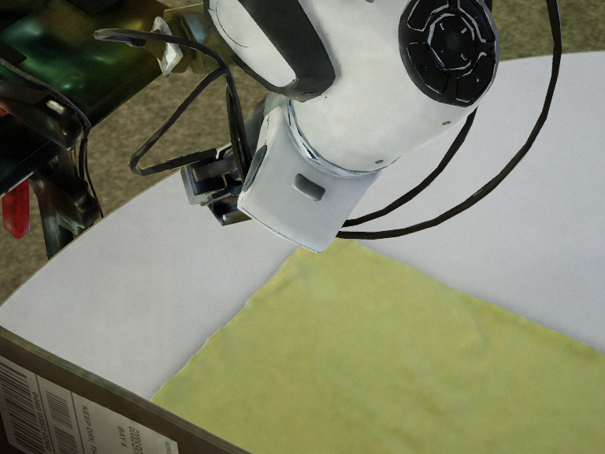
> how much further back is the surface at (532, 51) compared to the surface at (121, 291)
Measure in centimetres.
130
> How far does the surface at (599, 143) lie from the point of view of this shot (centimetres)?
140
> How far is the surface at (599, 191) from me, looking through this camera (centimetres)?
136
